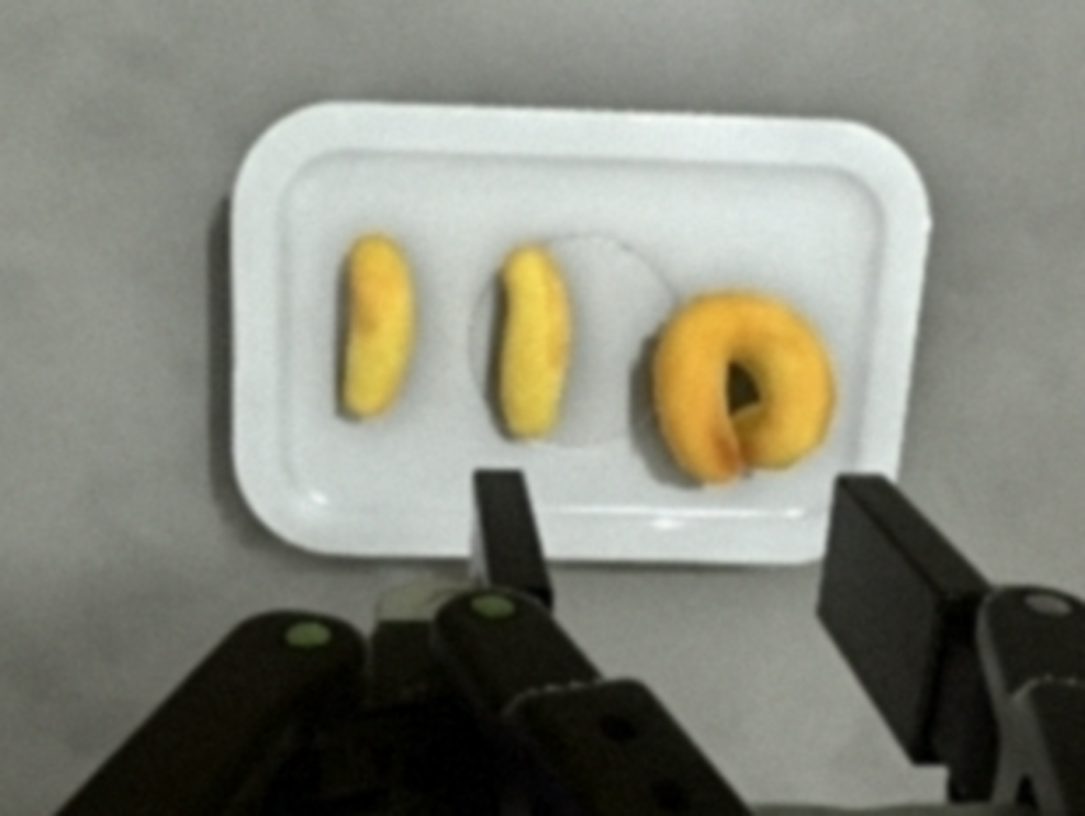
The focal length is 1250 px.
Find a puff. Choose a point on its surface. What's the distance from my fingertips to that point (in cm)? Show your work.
Where the fingertips would meet: at (677, 533), depth ≈ 17.3 cm
Puff: at (383, 264), depth ≈ 27.2 cm
Forward = object depth - fingertip depth = 27.2 - 17.3 = 9.9 cm
Right of the fingertips ≈ -4.5 cm
Down from the fingertips ≈ -5.3 cm
Distance = sqrt(forward^2 + right^2 + down^2) = sqrt(9.9^2 + (-4.5)^2 + (-5.3)^2) = 12.1 cm
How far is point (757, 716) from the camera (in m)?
0.355
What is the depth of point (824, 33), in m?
0.308
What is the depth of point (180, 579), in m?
0.338
